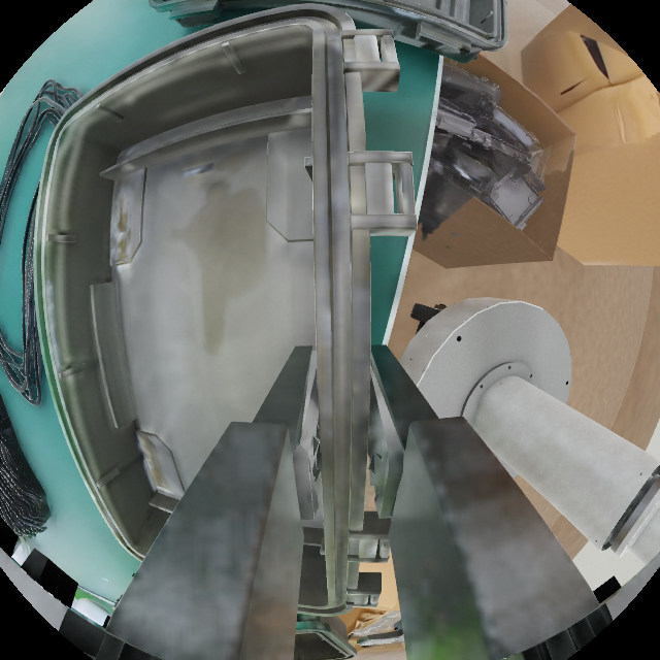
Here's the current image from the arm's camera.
Is the spot at (405,418) more in the foreground than the spot at (239,129)? Reply YES or NO.
YES
Which object has the greater depth, the spot at (230,248) or the spot at (505,386)?
the spot at (505,386)
Tell me the distance from the camera to the spot at (532,223). (in m)
approximately 0.478m
Give me the depth of the spot at (107,522). (in m)
approximately 0.068m
How far is the spot at (131,390) from me, looking through this camera, in m?
approximately 0.088m
